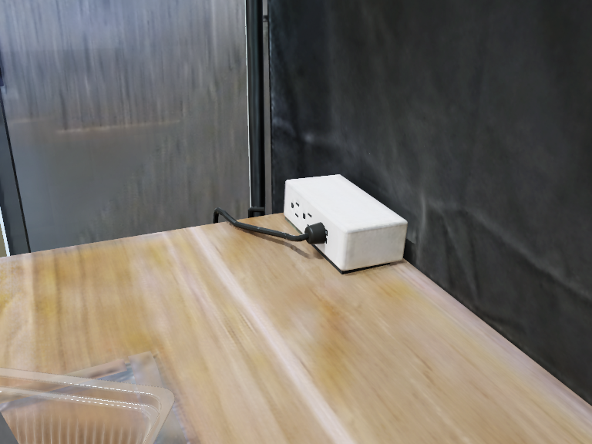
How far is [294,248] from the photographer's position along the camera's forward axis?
0.607 metres

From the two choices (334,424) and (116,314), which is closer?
(334,424)

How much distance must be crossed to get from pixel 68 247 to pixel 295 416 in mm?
323

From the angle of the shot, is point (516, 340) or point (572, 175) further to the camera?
point (516, 340)

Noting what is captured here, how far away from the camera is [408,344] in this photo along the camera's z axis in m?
0.463

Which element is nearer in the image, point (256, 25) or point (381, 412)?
point (381, 412)

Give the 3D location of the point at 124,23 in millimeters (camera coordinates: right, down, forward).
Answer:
(-477, -553, 1669)

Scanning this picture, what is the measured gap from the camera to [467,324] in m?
0.490

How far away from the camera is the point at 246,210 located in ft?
6.790

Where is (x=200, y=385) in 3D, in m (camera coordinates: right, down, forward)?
(-0.066, 0.114, 0.417)

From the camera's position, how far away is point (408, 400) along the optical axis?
16.00 inches

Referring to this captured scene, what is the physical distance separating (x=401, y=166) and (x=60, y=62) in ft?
4.443

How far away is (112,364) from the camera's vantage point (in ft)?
1.431

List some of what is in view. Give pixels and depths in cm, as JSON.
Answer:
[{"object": "white power outlet box", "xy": [358, 216], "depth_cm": 56.9}]

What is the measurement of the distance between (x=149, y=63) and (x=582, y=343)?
1570mm

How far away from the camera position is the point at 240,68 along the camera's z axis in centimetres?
185.8

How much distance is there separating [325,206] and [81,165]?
4.485 feet

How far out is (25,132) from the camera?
1.676m
